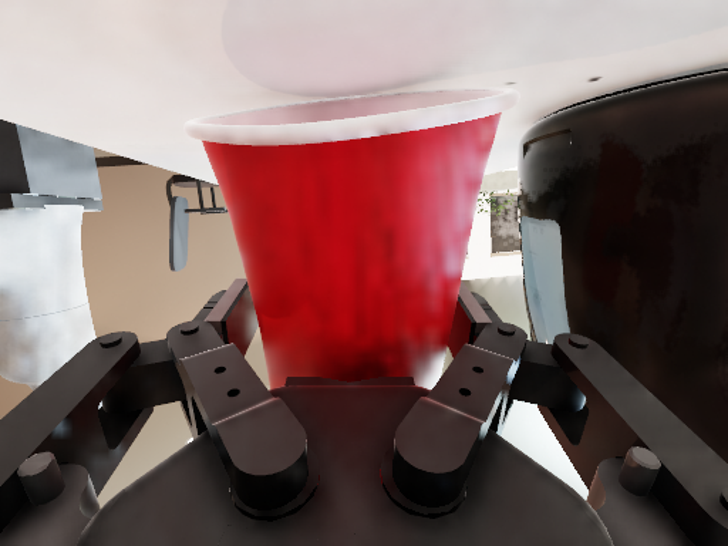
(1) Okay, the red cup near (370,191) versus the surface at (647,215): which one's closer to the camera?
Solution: red cup near (370,191)
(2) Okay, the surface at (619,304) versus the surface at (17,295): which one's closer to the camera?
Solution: surface at (619,304)
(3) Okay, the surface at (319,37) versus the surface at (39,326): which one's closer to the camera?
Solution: surface at (319,37)
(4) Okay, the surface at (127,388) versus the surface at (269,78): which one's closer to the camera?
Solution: surface at (127,388)
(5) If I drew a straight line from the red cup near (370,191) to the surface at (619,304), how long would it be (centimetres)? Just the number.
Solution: 16
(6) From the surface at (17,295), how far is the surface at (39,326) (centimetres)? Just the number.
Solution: 5
